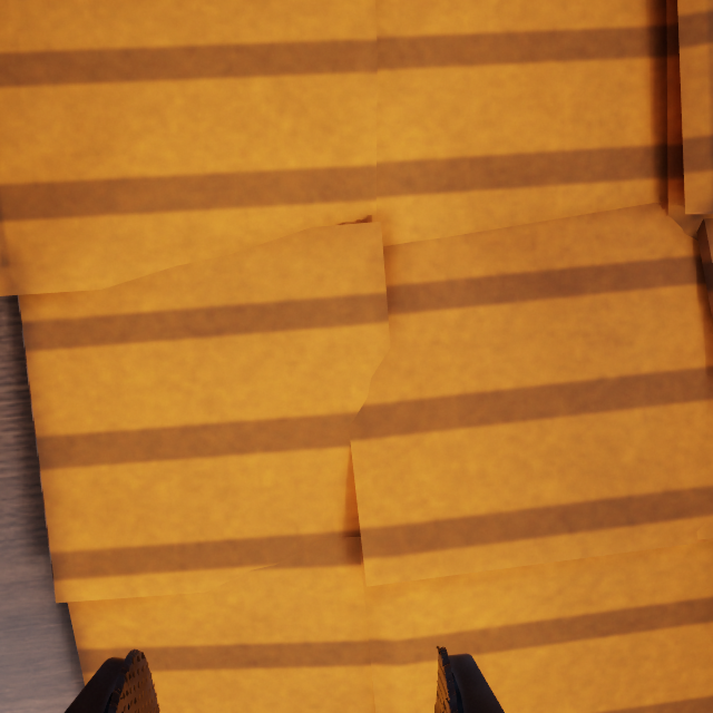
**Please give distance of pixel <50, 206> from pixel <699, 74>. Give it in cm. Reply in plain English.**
Looks like 14.1 cm.

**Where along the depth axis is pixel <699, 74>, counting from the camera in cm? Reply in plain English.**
I'd say 16.9 cm.

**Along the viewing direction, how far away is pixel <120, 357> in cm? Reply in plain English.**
Approximately 17.2 cm.

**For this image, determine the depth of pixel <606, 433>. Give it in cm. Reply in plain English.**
It's roughly 17.5 cm from the lens.

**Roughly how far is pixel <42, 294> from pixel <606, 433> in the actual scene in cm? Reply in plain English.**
About 12.8 cm.

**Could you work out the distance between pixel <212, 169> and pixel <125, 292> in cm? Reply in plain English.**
3.3 cm

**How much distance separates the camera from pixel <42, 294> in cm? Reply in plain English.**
I'd estimate 17.0 cm.

